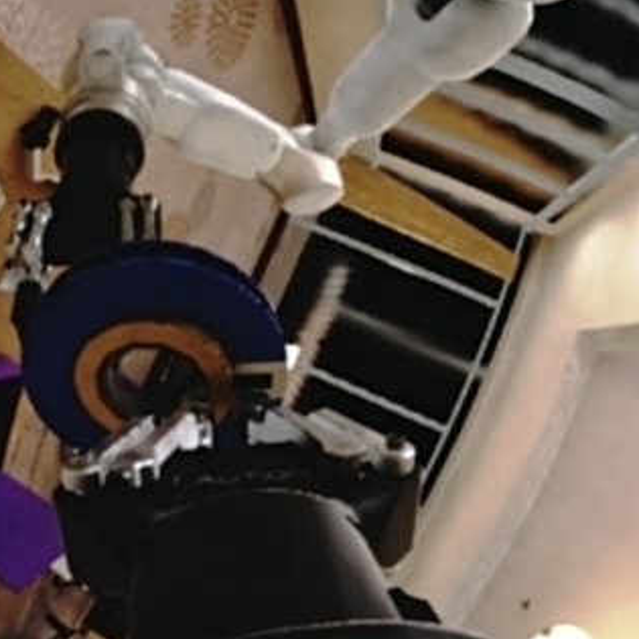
- camera range to the blue reel at (163, 276): 19.7 cm
- camera range to point (69, 35): 122.8 cm
- camera range to point (15, 108): 44.7 cm
- camera range to point (282, 169): 62.0 cm
- camera range to point (230, 293): 20.8 cm
